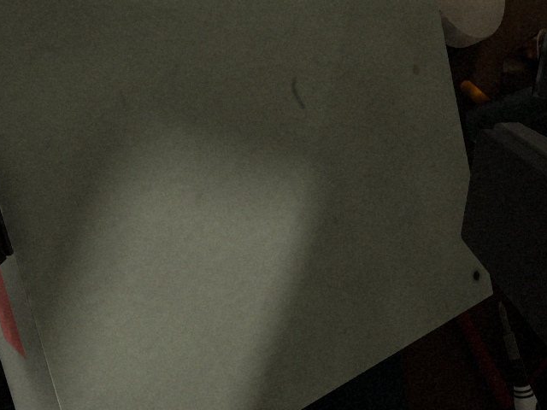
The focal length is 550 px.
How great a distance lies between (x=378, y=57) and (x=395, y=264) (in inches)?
2.64

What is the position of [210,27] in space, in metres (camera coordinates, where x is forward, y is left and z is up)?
(0.143, 0.016, 0.046)

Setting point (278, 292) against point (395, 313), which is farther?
point (395, 313)

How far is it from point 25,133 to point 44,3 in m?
0.029

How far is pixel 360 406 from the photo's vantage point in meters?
0.312

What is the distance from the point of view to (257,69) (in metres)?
0.151

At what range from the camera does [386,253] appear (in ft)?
0.583

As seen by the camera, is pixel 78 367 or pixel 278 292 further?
pixel 278 292

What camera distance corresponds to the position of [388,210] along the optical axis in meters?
0.179

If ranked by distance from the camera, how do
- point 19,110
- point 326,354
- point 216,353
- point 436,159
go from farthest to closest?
point 436,159 → point 326,354 → point 216,353 → point 19,110

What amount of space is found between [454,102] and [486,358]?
9.27 inches

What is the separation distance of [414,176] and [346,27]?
0.054 metres

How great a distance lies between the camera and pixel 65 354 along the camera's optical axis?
0.392ft

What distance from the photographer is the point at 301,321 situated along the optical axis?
6.18 inches

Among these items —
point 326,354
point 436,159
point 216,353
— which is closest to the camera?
point 216,353

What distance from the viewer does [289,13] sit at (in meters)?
0.158

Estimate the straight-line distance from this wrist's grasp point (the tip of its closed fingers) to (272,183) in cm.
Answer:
6.6

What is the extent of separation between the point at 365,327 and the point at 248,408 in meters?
0.046

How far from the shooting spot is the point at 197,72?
0.141 m

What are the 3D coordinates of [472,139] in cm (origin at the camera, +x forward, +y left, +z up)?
(41.6, -14.9, 4.9)

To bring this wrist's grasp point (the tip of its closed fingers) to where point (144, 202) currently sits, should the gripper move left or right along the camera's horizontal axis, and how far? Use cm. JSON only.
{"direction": "left", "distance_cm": 2.5}

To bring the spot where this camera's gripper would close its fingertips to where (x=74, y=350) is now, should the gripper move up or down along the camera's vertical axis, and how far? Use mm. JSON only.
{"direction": "down", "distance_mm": 35}

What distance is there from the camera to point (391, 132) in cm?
18.1

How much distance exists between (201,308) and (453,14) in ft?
1.082

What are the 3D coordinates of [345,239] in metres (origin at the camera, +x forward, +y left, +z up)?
(0.168, -0.022, -0.010)

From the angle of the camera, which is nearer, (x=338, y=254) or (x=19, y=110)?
(x=19, y=110)

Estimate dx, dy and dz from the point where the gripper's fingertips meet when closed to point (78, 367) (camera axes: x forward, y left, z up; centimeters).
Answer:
(3.4, 3.7, -3.8)
